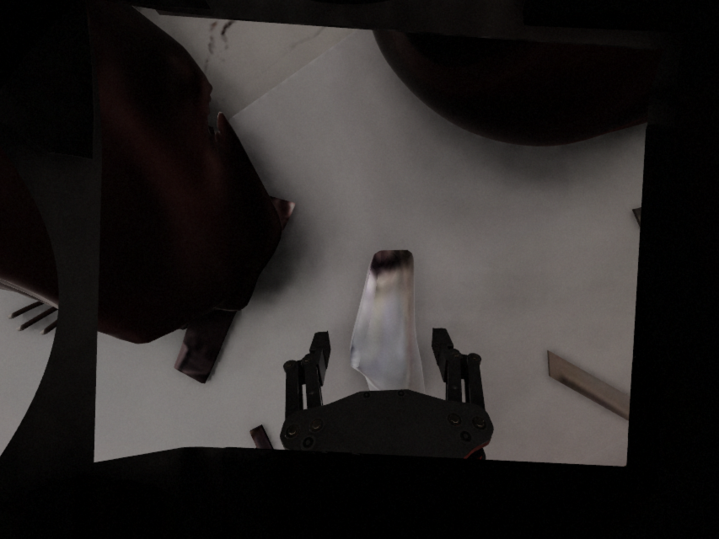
Query: Give the 3D distance separating the surface at (142, 66) and the surface at (199, 340). Use cm. Leave out the unit.
Result: 19.0
Query: What's the distance to the surface at (125, 440) from the camera position? Use cm. Leave out the unit.
Result: 24.2
Query: The surface at (589, 327) from the surface at (18, 401), distance? Use cm. Leave out the unit.
Result: 50.3
